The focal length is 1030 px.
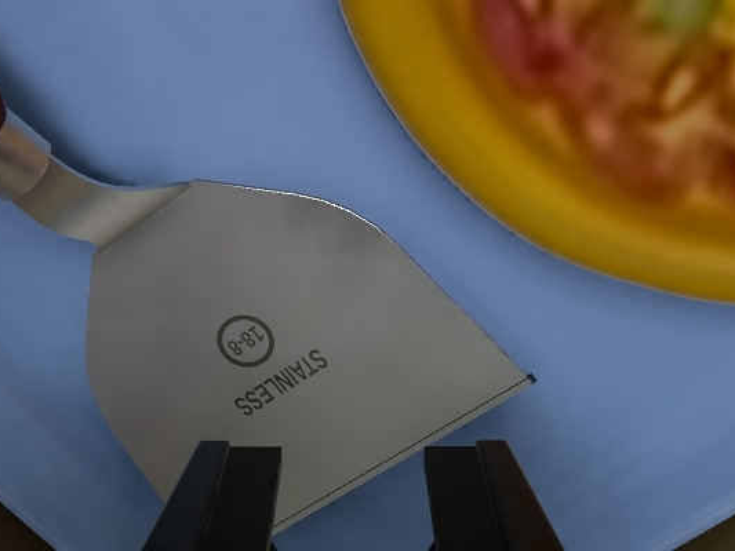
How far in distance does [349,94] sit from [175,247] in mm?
50

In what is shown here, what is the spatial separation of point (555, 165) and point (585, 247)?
0.67 inches

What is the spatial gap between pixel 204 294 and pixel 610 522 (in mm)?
105

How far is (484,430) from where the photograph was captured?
23.4 cm

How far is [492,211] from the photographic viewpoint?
20.1 cm

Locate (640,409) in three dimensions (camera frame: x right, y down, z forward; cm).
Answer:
(6.1, 3.0, 23.0)

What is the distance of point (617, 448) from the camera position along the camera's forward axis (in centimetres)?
23.4

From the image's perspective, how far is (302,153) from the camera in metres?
0.21

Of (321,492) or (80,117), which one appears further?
(321,492)

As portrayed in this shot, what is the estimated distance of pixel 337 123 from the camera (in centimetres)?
20.7

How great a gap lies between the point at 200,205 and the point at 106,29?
40 millimetres

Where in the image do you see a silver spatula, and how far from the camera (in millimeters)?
(360, 327), 222 millimeters

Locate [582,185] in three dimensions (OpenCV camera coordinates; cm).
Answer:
(4.1, -1.7, 19.8)

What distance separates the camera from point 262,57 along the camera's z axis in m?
0.20

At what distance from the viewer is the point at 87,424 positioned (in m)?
0.24

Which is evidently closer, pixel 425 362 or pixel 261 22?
pixel 261 22

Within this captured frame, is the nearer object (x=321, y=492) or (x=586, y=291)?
(x=586, y=291)

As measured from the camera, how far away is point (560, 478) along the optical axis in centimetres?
23.8
